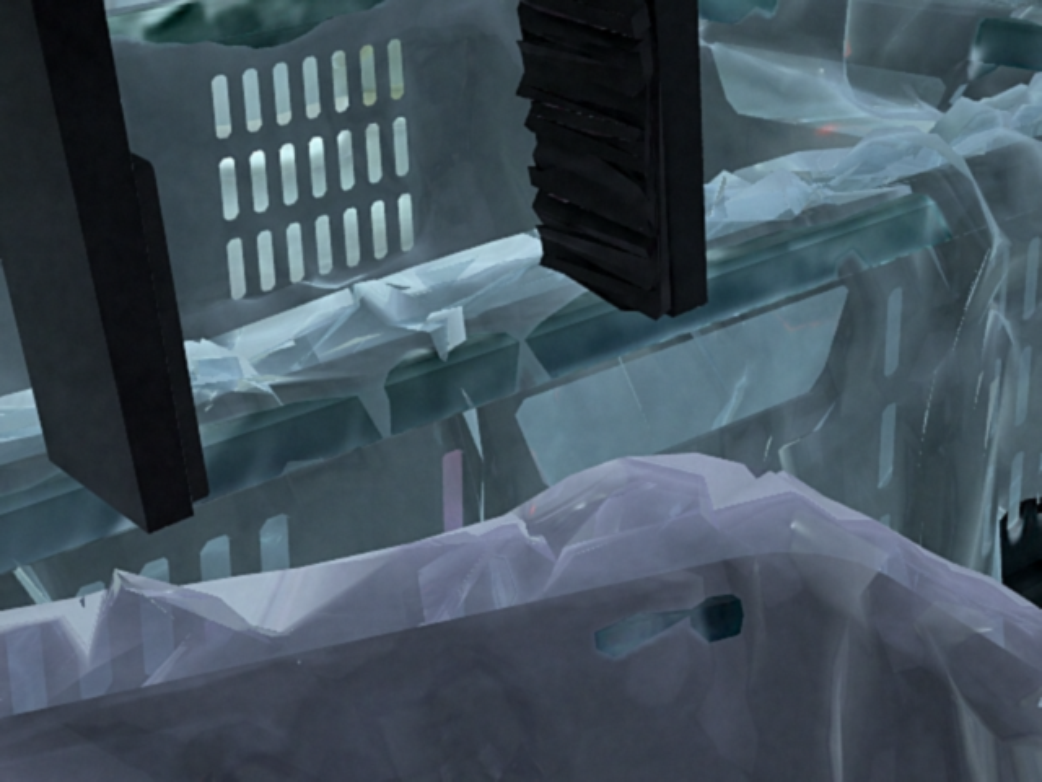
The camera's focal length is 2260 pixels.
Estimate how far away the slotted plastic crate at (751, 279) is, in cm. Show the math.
Physical span ≈ 1.6 cm
Edge pixels: (724, 247), (746, 312)
Apparent span = √((746 − 724)² + (312 − 247)²) = 69 px
Depth = focal length × physical span / apparent span = 2260 × 1.6 / 69 = 52.4 cm
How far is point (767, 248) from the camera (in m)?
0.534
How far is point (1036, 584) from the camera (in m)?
0.671
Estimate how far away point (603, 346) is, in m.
0.499
